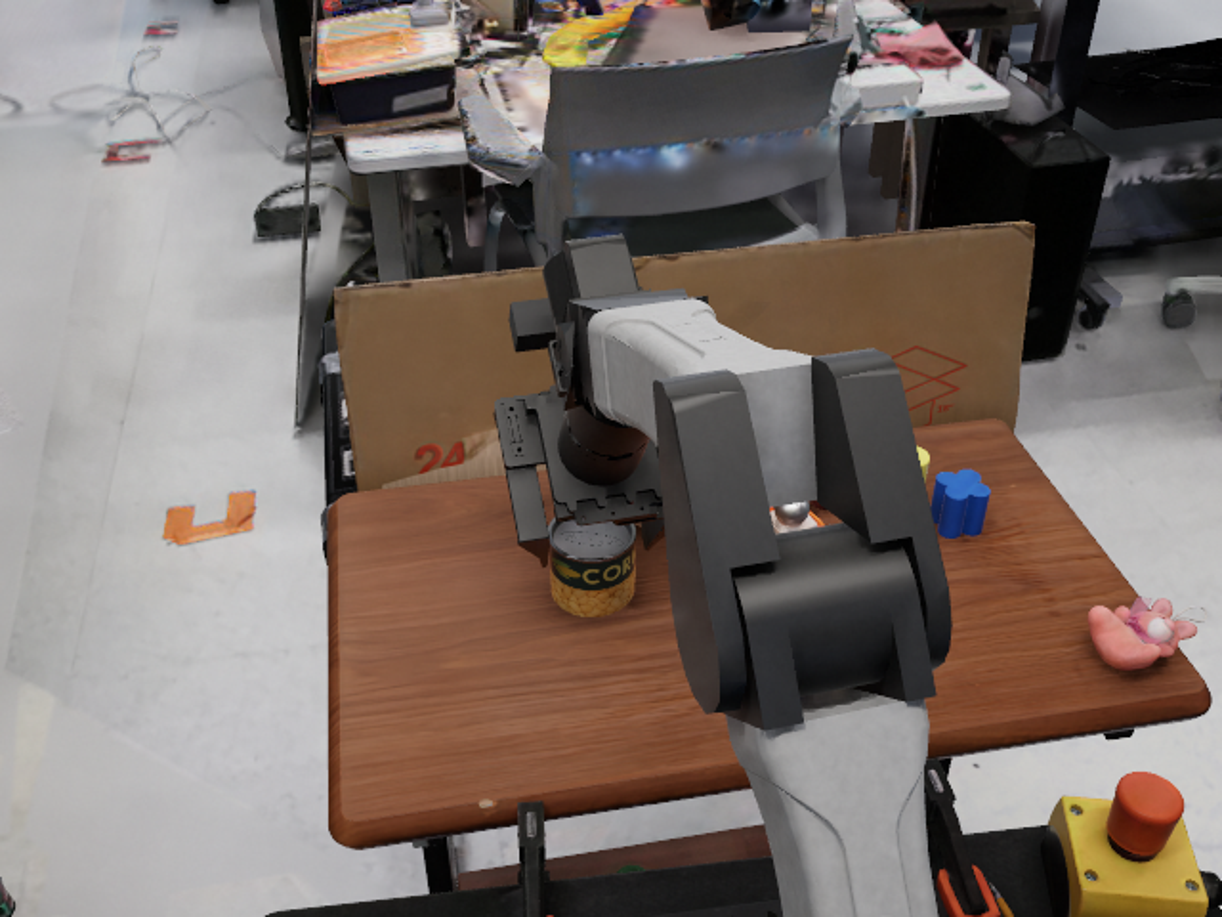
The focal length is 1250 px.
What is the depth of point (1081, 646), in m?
0.895
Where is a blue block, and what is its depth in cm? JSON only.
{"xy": [949, 514], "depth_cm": 97.9}
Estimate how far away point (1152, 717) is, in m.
0.854
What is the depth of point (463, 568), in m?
0.969
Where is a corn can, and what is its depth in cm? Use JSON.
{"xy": [585, 595], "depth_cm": 90.8}
